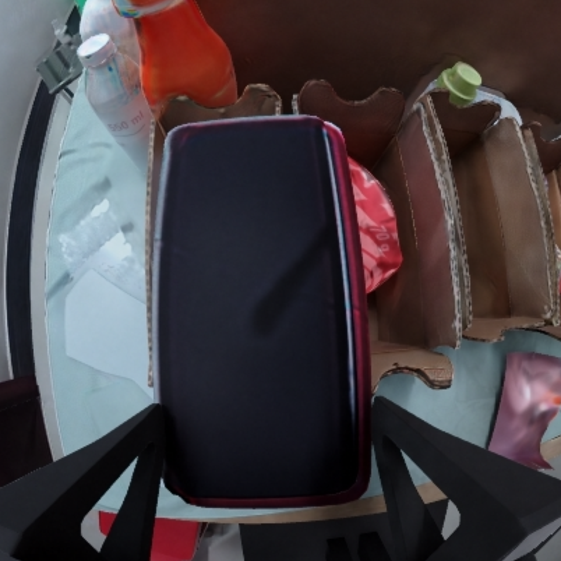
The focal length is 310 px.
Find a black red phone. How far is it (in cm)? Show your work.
Location: (222, 334)
Opposite edges: (150, 316), (366, 309)
Apparent span = sqrt((366 - 150)^2 + (316 - 309)^2) = 216 px
True span: about 8.3 cm
Distance = focal length * true span / apparent span = 310 * 8.3 / 216 = 11.9 cm
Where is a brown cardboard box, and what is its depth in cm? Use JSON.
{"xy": [504, 277], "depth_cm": 25.7}
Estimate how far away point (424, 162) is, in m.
0.204
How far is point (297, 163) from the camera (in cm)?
11.9
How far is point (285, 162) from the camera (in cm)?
12.0
